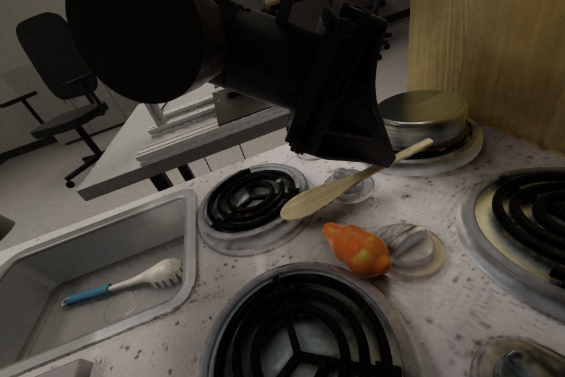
Which one's further back, the orange vegetable or the cooking utensil at (158, 271)?
Answer:
The cooking utensil.
Do you know how wide the orange vegetable is (inches)?
Answer:
About 1.1 in.
Measure longest side of the orange vegetable. Report lengths in inches.
Answer:
About 2.3 in.
